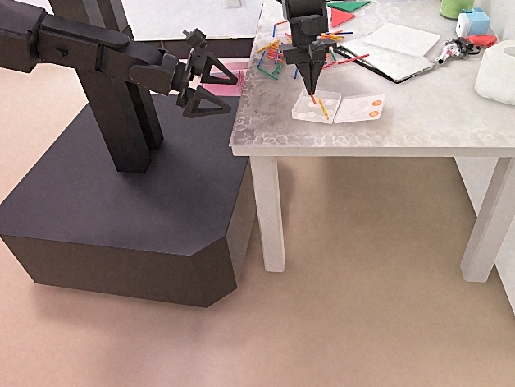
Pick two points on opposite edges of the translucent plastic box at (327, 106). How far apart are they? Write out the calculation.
Physical span ~ 17.5 cm
Edges: (294, 105), (382, 109)
Apparent span = sqrt((382 - 294)**2 + (109 - 105)**2) = 88 px
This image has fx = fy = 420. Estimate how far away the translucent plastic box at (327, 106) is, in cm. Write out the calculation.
Distance from the camera = focal length * physical span / apparent span = 420 * 17.5 / 88 = 83.5 cm
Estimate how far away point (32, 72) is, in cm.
217.6
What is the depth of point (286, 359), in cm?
92.7
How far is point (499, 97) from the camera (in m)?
0.809
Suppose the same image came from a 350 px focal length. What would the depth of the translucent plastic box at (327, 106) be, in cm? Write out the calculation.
Distance from the camera = focal length * physical span / apparent span = 350 * 17.5 / 88 = 69.6 cm
